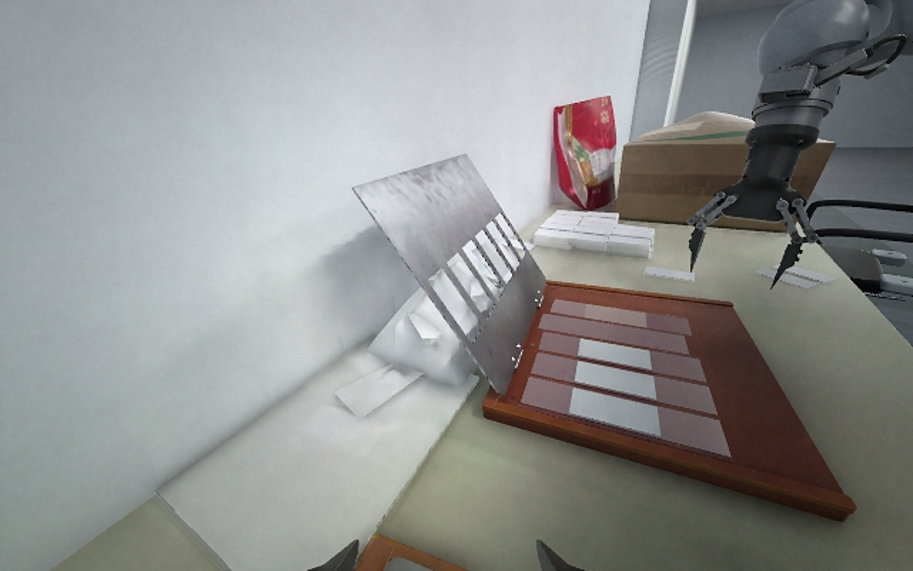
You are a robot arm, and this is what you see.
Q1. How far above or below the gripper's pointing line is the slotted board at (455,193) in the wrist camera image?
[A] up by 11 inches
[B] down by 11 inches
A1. [A]

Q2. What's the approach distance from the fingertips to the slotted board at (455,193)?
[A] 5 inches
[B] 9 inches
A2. [B]

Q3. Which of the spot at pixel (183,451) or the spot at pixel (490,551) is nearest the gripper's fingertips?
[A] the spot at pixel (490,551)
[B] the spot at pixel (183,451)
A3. [A]

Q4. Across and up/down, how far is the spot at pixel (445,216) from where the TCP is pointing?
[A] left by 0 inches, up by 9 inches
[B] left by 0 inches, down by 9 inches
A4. [A]

